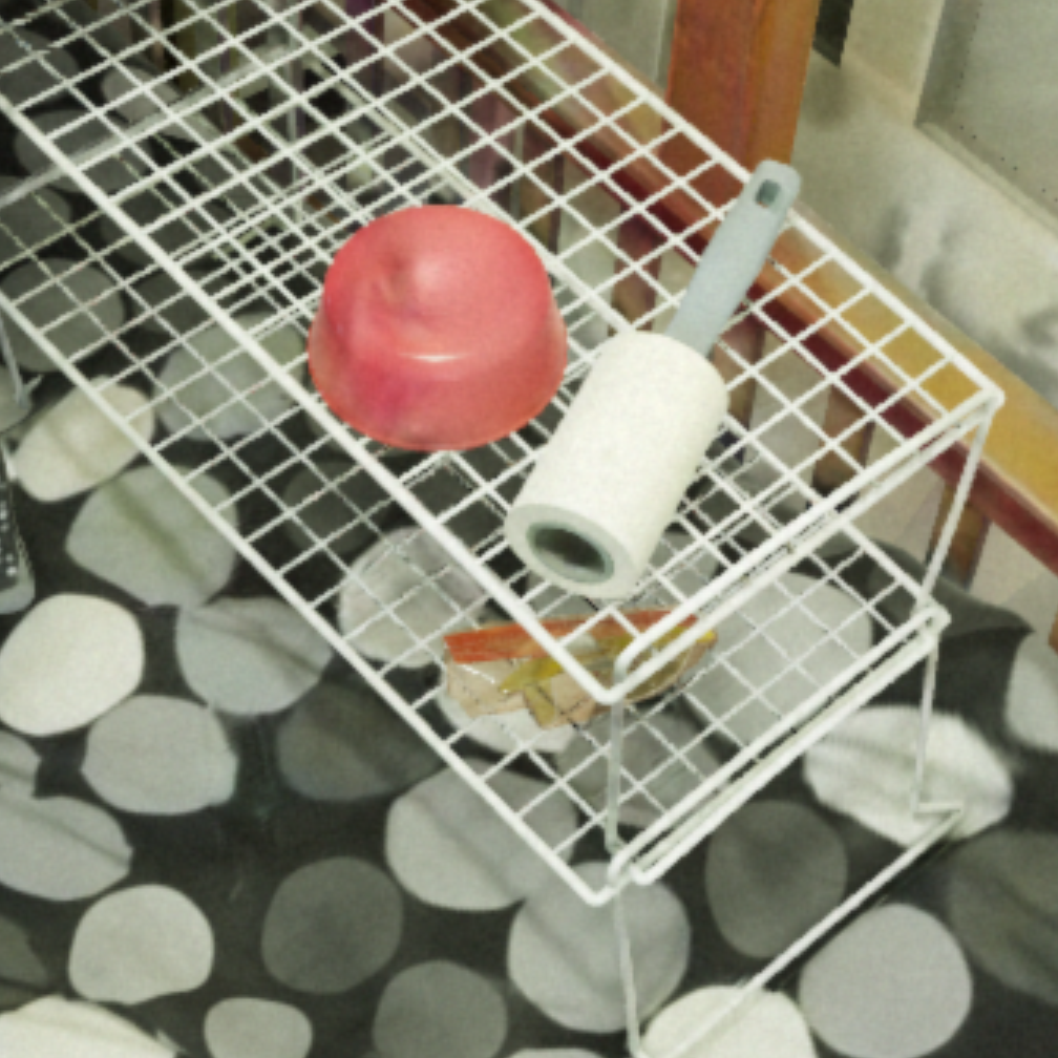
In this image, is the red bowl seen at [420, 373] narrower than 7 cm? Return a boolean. False
